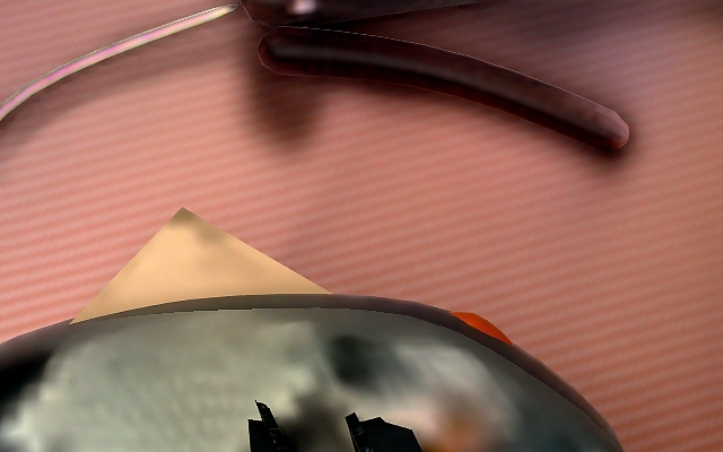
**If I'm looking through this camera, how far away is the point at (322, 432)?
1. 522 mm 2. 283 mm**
1

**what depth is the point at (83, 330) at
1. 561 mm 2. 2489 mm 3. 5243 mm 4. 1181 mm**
1

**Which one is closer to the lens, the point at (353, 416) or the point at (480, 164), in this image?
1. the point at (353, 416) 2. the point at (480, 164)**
1

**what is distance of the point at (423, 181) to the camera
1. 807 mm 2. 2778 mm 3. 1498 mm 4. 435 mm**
1

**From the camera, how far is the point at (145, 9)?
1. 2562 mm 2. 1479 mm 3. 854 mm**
3

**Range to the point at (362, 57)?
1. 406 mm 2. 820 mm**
2

